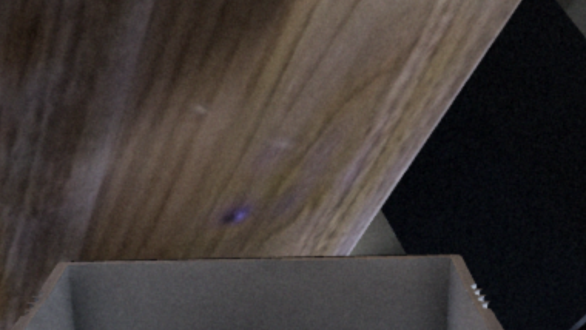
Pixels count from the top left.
point 548,91 further than 50 cm from cam
(yes/no)
Answer:
yes
Estimate the camera's range to point 447,101. No need to be exact.
Answer:
28 cm
What's the depth to point 199,215? No need to be exact.
Answer:
27 cm
